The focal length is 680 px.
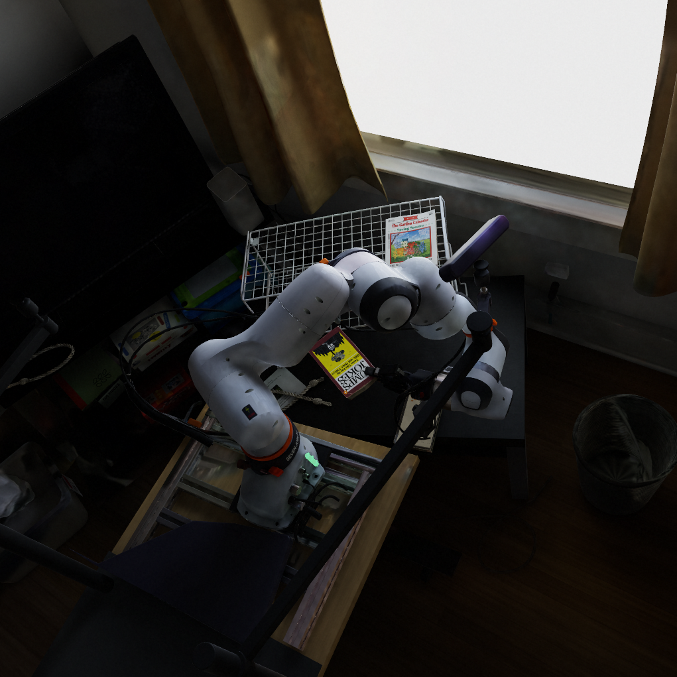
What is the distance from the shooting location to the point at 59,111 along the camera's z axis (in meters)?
1.87

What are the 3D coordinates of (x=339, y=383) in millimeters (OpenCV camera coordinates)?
(2, 112, 1683)

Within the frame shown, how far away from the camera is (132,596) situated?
1.52 metres

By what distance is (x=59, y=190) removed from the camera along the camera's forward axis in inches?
79.45

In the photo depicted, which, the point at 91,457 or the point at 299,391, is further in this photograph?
the point at 91,457

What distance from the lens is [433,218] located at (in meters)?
1.75

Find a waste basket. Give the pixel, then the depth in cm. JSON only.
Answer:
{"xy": [634, 440], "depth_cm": 205.5}

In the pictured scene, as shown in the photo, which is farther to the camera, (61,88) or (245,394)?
(61,88)

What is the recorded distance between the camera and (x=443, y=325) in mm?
1336

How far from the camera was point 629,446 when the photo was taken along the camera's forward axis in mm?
2095

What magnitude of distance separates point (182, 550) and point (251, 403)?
489 millimetres

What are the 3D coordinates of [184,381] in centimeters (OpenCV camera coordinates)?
(-58.1, 16.2, 254.1)

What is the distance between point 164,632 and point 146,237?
1.33 m

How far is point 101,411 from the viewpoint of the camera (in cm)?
265.2

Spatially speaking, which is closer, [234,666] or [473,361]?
[234,666]

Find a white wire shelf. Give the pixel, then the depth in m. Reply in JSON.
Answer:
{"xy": [443, 209], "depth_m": 1.795}

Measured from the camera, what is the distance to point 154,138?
209.9cm

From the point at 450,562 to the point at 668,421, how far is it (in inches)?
29.21

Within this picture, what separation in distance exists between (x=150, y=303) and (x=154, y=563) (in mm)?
1019
